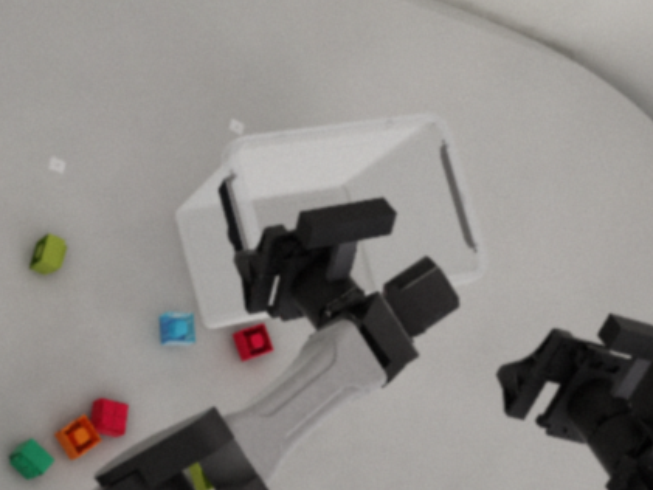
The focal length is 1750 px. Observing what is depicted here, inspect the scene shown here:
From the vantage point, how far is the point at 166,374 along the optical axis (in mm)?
1851

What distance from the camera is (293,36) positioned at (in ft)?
6.767

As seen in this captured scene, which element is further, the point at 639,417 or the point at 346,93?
the point at 346,93

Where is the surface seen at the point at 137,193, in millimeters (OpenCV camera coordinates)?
(-205, -56, 1891)

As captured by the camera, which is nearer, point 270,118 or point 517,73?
point 270,118

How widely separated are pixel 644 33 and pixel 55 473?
989 mm

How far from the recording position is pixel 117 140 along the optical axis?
1.896 m

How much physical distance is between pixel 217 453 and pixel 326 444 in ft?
1.827

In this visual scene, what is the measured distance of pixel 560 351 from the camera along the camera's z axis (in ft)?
5.459

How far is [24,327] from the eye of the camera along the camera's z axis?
69.98 inches

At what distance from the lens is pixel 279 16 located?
2.060 m

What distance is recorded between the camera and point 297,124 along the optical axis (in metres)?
2.030

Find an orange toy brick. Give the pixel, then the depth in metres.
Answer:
(73, 431), 1.756 metres

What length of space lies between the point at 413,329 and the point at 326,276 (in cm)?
10.3

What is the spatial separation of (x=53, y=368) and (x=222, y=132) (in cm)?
35.5

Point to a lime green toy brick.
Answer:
(50, 258)

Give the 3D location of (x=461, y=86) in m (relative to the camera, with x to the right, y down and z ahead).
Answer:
(0.167, -0.197, 2.181)

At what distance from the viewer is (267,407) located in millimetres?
1402

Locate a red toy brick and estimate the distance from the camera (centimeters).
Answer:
[107,424], 177.2 centimeters

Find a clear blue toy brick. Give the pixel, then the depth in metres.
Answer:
(174, 329), 1.845 metres

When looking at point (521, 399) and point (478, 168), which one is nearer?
point (521, 399)
